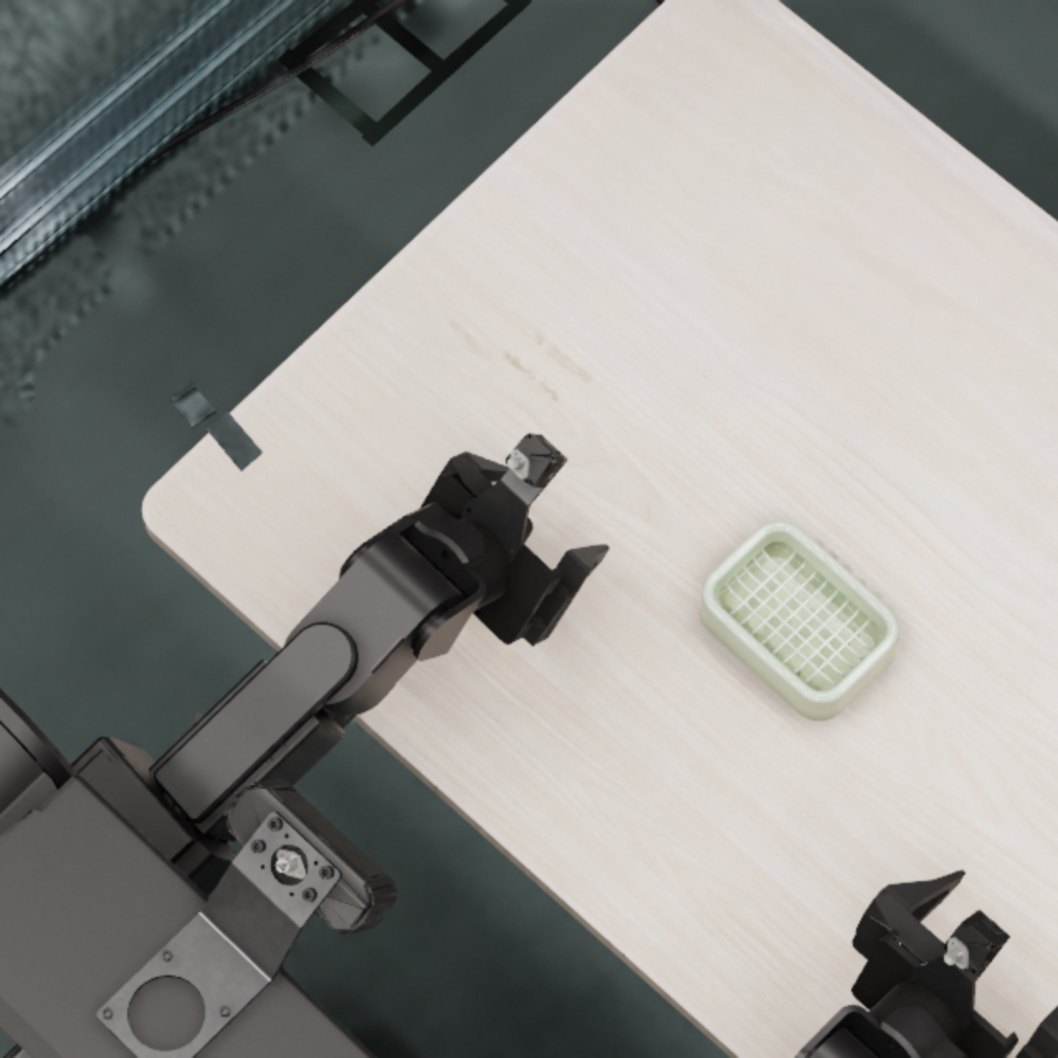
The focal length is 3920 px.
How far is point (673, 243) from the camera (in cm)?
273.6
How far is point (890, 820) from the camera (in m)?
2.57
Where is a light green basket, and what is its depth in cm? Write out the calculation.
Pixel: (787, 533)
Edge pixels: (729, 556), (869, 684)
Apparent size = √((869 - 729)² + (684 - 556)²) = 190 px
Actual size ≈ 12.6 cm
Distance from the camera = focal length × actual size / apparent size = 3920 × 12.6 / 190 = 260.0 cm
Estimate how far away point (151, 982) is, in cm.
201.5
